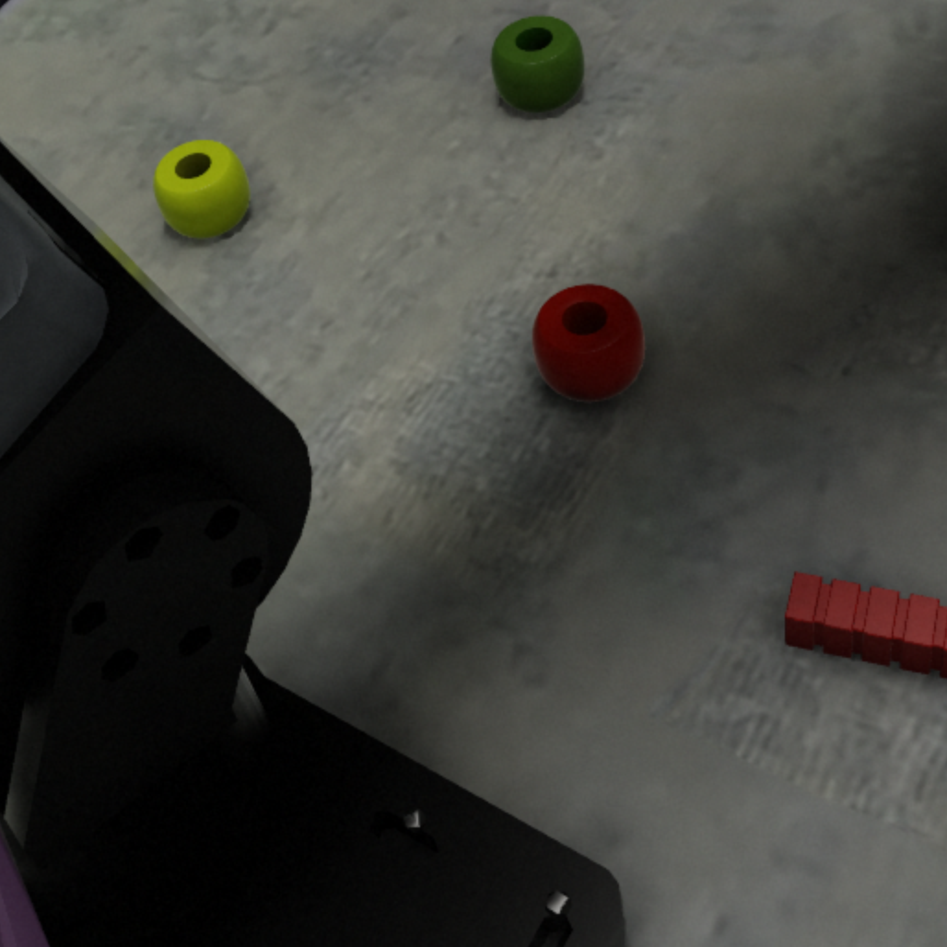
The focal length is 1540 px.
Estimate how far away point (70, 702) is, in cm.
22.8
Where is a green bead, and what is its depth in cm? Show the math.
Pixel: (544, 59)
Endpoints: (537, 16), (537, 111)
Size in the image = 111 - 16 = 95 px
True size ~ 3.0 cm
Distance from the camera = focal length * true size / size in the image = 1540 * 3.0 / 95 = 48.6 cm
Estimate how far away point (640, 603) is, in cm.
35.4
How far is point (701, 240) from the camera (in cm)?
42.6
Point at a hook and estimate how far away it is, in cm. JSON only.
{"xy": [914, 640], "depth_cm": 32.0}
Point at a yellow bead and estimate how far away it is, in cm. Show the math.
Pixel: (185, 198)
Endpoints: (180, 145), (223, 231)
Size in the image = sqrt((223 - 180)**2 + (231 - 145)**2) = 96 px
True size ~ 3.0 cm
Distance from the camera = focal length * true size / size in the image = 1540 * 3.0 / 96 = 48.1 cm
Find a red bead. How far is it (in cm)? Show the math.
Pixel: (597, 349)
Endpoints: (588, 284), (588, 401)
Size in the image = 401 - 284 = 117 px
True size ~ 3.0 cm
Distance from the camera = focal length * true size / size in the image = 1540 * 3.0 / 117 = 39.5 cm
